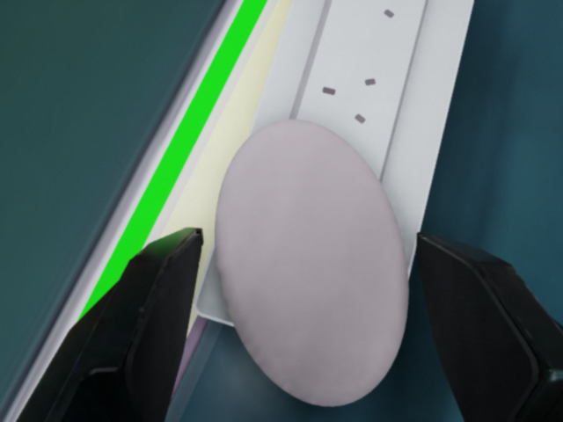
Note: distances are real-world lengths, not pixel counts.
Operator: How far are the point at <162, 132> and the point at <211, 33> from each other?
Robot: 43 mm
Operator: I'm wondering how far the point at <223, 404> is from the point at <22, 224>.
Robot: 92 mm
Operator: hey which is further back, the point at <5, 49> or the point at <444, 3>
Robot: The point at <5, 49>
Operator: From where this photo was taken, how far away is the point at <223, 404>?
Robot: 119 mm
